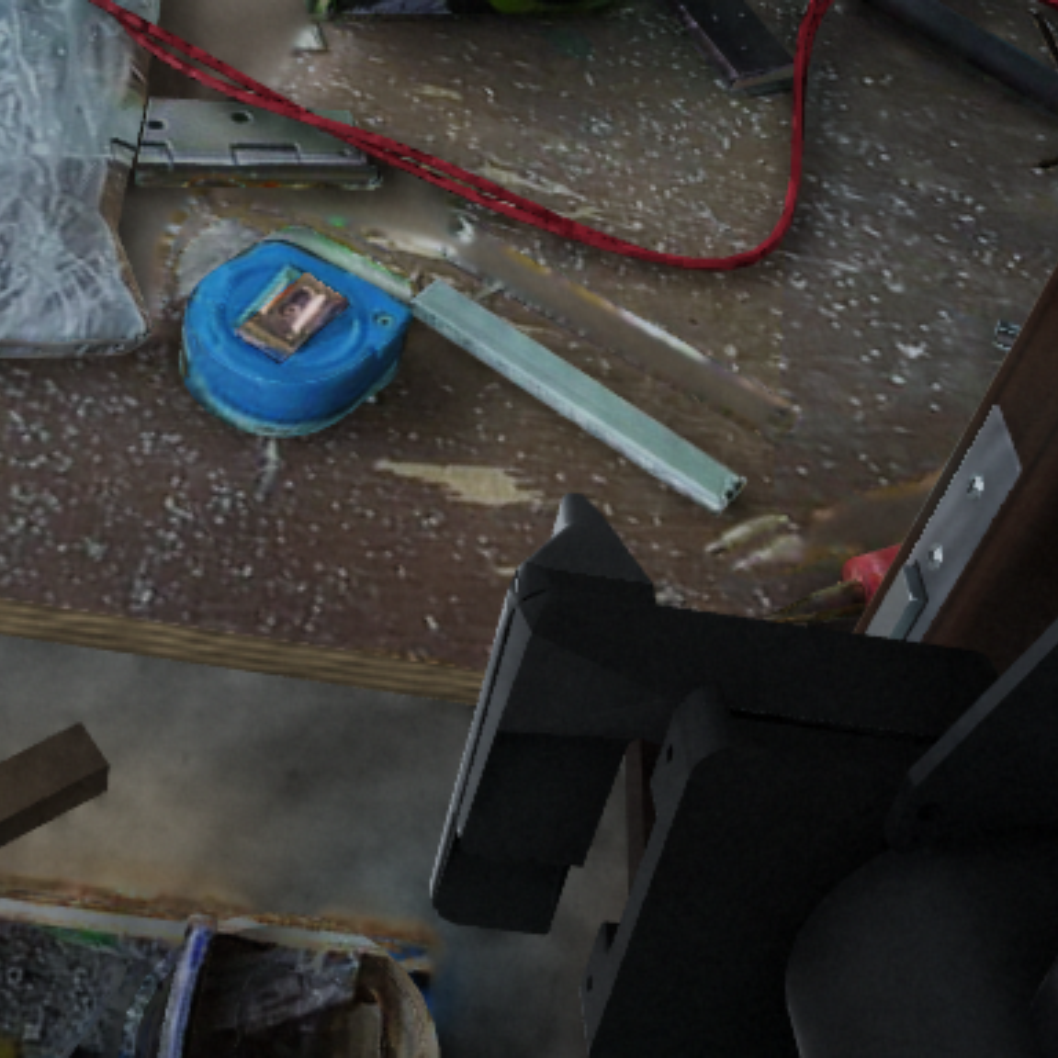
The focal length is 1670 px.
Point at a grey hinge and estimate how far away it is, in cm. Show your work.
Pixel: (208, 130)
Edge pixels: (140, 141), (349, 144)
Apparent size = sqrt((349 - 140)**2 + (144 - 141)**2) = 209 px
True size ~ 6.7 cm
Depth = focal length * true size / apparent size = 1670 * 6.7 / 209 = 53.5 cm
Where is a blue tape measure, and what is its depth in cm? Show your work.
Pixel: (312, 340)
Edge pixels: (190, 295), (373, 393)
Apparent size = sqrt((373 - 190)**2 + (393 - 295)**2) = 208 px
True size ~ 5.8 cm
Depth = focal length * true size / apparent size = 1670 * 5.8 / 208 = 46.6 cm
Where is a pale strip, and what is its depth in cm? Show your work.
Pixel: (646, 442)
Edge pixels: (419, 294), (732, 498)
Apparent size = sqrt((732 - 419)**2 + (498 - 294)**2) = 374 px
True size ~ 11.2 cm
Depth = focal length * true size / apparent size = 1670 * 11.2 / 374 = 50.0 cm
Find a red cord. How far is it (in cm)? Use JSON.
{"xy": [731, 263], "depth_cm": 53.5}
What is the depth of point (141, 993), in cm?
109.2
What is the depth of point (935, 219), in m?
0.577
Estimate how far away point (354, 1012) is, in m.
1.125
